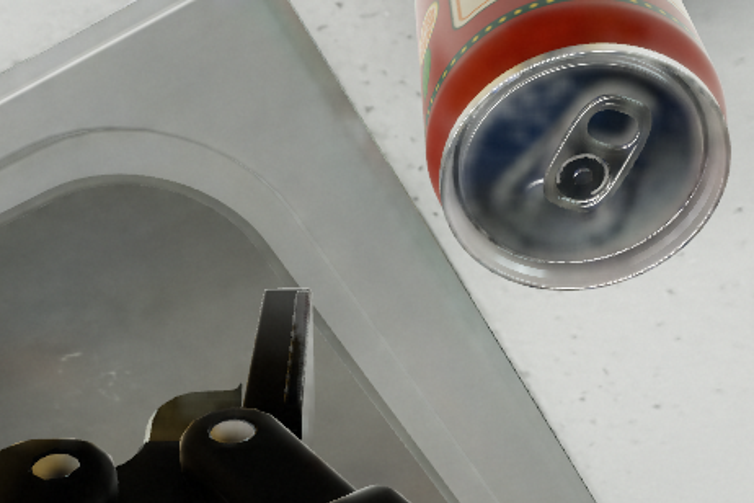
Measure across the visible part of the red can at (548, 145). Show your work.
Physical size ≈ 5.6 cm
Opposite edges: (424, 145), (730, 145)
Apparent size = 730 - 424 = 306 px
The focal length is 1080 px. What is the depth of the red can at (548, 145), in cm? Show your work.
Depth = focal length × physical size / apparent size = 1080 × 5.6 / 306 = 19.8 cm
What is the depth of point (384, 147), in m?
0.32
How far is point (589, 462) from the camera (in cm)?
41.2
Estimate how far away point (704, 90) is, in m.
0.19
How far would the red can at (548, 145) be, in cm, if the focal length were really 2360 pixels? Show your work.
Depth = focal length × physical size / apparent size = 2360 × 5.6 / 306 = 43.2 cm
